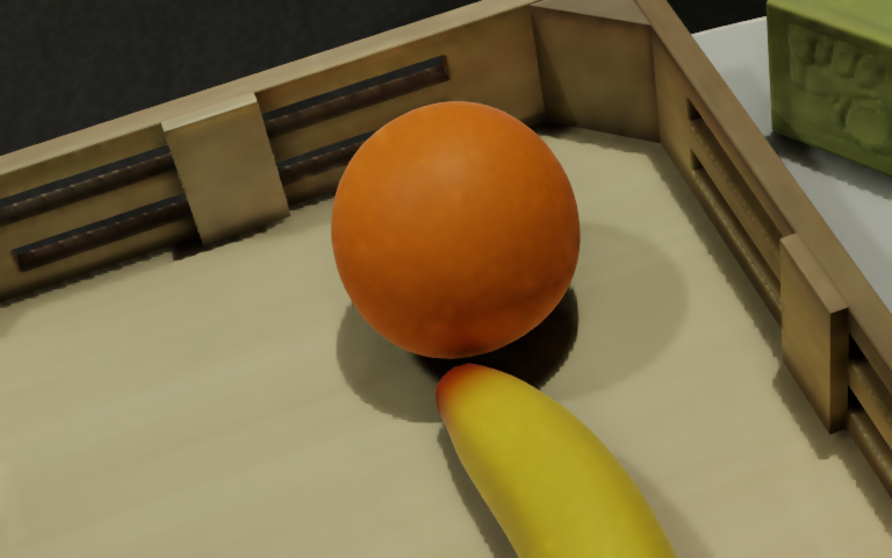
> Width across the orange fruit at (475, 179), please.
About 69 mm
> Can you tell how far the yellow banana at (501, 420) is from the camera?
About 465 mm
